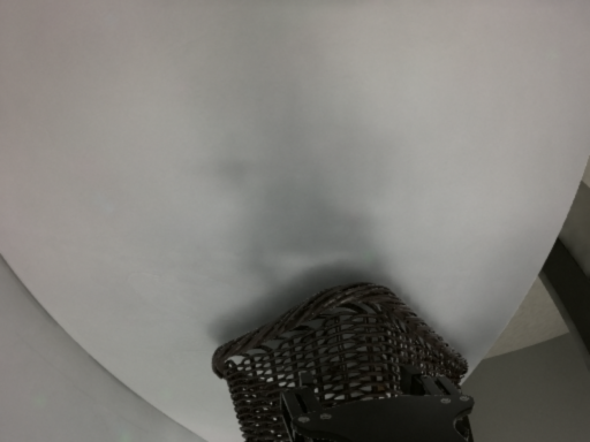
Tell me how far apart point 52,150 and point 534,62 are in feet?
1.060

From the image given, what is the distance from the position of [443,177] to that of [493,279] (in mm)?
139

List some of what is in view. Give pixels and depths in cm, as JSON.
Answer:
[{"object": "dark brown basket", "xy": [278, 326], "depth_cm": 22.4}]

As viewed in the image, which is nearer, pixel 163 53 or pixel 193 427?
pixel 163 53

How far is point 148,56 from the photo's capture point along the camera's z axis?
0.444ft

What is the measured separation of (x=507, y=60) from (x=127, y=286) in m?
0.342

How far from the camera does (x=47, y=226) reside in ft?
0.688

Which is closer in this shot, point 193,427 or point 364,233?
point 364,233

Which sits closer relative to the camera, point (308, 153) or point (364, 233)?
point (308, 153)

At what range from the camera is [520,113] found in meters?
0.148

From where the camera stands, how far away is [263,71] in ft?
0.471

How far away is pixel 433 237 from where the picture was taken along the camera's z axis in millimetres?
211

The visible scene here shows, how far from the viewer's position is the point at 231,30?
13.0cm

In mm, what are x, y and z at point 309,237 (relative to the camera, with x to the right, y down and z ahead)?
(10, 12, 212)

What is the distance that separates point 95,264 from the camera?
0.774 feet

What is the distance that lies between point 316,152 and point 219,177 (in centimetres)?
6.1

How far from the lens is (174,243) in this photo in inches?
8.55

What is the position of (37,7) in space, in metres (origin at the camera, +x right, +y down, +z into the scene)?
(-0.156, -0.130, 0.105)
